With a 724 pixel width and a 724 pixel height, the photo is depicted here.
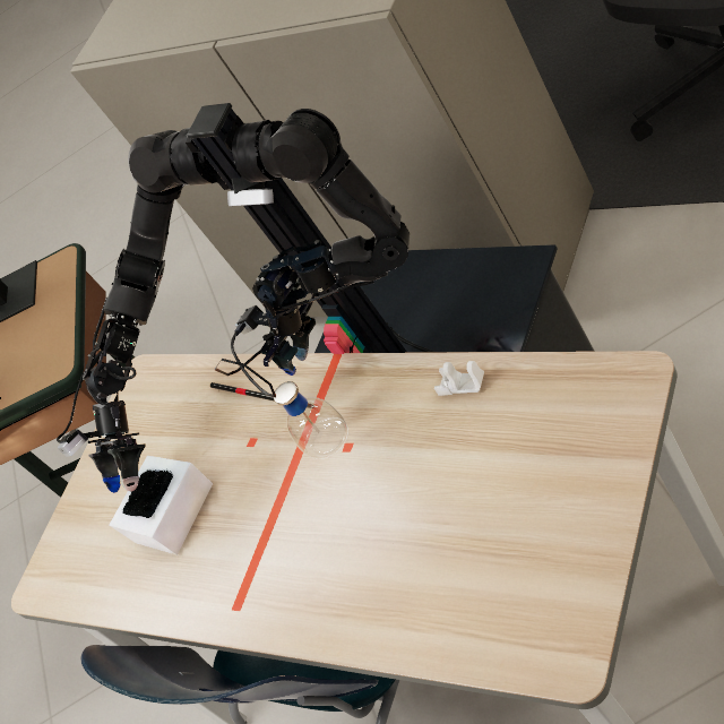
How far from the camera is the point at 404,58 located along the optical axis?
2434 mm

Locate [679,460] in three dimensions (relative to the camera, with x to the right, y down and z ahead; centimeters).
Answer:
(55.6, 17.4, 210.1)

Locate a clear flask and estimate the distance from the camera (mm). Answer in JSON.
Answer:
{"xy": [320, 434], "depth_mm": 2093}

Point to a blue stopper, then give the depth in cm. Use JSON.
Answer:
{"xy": [294, 397], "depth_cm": 204.8}

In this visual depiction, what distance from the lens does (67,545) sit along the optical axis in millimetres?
2321

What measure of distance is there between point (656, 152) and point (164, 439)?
1645mm

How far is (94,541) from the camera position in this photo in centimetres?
229.3

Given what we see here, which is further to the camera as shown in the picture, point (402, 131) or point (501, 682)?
point (402, 131)

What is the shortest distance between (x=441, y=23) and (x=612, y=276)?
873mm

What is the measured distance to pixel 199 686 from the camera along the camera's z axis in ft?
6.960

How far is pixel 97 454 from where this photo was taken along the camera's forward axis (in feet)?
7.171

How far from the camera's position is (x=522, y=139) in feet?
9.358

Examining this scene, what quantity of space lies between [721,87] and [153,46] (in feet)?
5.128

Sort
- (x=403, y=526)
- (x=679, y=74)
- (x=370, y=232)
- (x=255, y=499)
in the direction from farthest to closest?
(x=679, y=74)
(x=370, y=232)
(x=255, y=499)
(x=403, y=526)

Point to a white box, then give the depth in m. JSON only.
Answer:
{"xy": [170, 524], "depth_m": 2.151}

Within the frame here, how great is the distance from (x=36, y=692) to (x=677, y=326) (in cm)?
188.0

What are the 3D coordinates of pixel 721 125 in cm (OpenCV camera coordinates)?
(95.9, -63.3, 320.0)

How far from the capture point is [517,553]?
1.845 meters

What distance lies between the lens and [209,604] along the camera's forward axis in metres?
2.067

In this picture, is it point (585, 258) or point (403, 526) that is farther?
point (585, 258)
